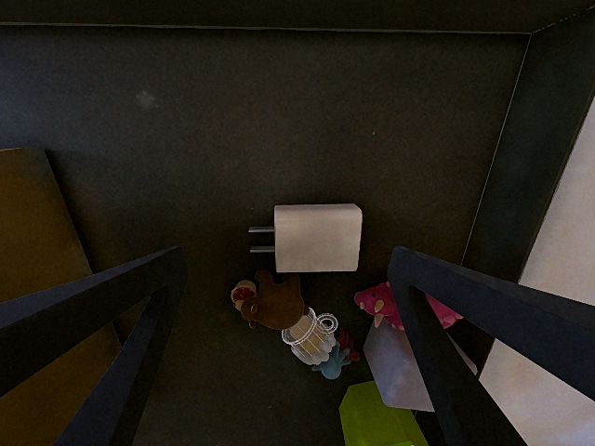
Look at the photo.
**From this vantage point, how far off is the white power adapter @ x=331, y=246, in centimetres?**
Approximately 12.0 cm

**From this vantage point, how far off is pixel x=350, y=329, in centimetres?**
Approximately 16.2 cm

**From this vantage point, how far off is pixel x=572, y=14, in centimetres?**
Approximately 9.6 cm

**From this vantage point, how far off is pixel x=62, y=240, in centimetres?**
Approximately 11.4 cm

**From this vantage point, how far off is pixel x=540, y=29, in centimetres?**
Approximately 10.8 cm

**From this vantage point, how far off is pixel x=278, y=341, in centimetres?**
Approximately 16.2 cm

